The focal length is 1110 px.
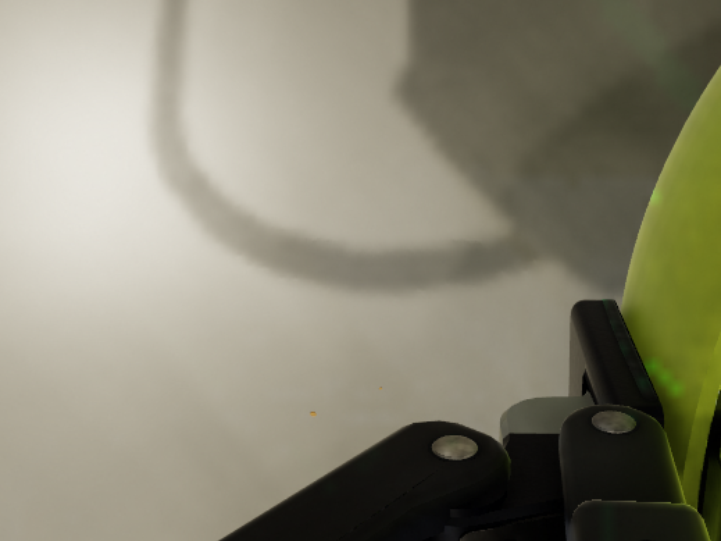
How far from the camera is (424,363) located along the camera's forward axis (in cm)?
27.3

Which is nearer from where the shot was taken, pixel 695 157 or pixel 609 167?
pixel 695 157

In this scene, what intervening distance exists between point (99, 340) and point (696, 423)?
0.566 feet

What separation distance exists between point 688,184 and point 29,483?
197mm

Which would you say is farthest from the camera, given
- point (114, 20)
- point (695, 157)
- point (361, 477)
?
point (114, 20)

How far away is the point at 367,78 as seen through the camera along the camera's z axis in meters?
0.25

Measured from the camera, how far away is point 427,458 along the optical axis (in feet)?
0.40

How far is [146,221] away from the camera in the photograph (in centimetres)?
25.9

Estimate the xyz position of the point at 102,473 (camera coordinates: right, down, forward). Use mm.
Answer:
(-65, 51, 281)

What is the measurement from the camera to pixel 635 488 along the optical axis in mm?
114

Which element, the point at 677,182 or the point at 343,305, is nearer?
the point at 677,182

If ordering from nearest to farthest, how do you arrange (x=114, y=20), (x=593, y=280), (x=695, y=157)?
1. (x=695, y=157)
2. (x=114, y=20)
3. (x=593, y=280)

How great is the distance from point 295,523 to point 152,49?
0.16 metres

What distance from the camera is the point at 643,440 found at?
0.12 meters

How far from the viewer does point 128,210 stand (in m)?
0.26

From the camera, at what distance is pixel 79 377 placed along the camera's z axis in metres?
0.27

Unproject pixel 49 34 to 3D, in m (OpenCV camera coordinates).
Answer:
(-0.068, -0.052, 0.244)

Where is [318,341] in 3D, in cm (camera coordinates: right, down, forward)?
(-1.0, 1.7, 27.1)

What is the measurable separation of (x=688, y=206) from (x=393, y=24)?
119 millimetres

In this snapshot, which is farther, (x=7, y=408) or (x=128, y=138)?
(x=7, y=408)

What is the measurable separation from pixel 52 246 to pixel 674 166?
0.16m

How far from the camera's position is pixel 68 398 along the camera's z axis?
27.4cm
